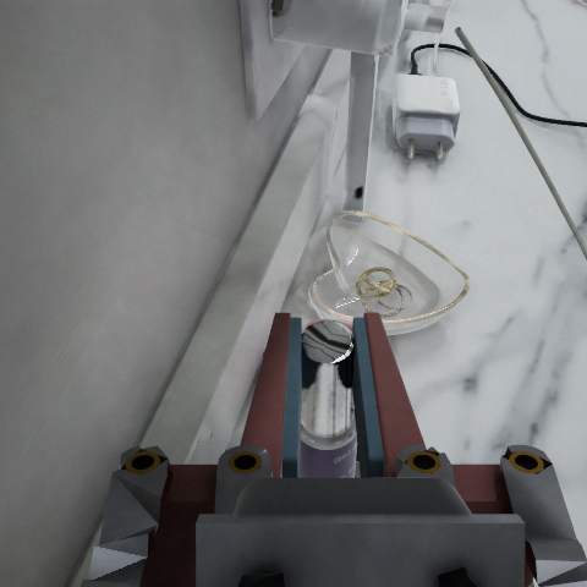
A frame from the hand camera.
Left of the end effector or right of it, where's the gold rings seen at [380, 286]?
right
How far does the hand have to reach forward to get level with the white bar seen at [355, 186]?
237 mm
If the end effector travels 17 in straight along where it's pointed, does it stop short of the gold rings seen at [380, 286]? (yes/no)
no
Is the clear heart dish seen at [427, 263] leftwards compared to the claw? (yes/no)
no
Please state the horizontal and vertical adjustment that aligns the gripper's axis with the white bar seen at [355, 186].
right 22 mm, then down 26 mm
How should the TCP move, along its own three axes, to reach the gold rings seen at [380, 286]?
right 33 mm, then down 64 mm, then forward 175 mm
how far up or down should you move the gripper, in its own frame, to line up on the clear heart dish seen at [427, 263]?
down 58 mm
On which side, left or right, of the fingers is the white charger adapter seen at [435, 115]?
right
